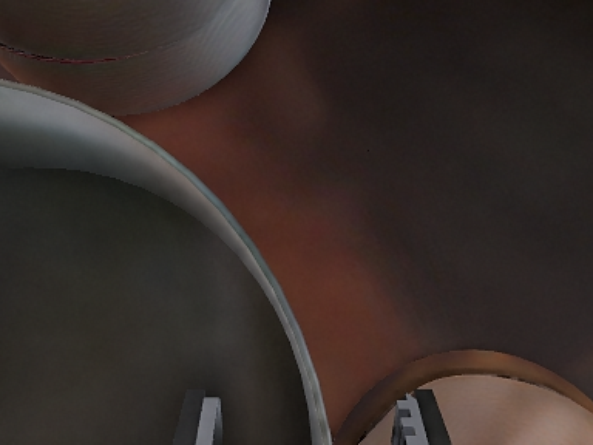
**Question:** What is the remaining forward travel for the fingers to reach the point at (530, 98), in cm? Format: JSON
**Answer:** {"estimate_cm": 20.2}

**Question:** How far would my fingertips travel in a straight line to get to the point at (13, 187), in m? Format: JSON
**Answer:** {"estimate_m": 0.099}

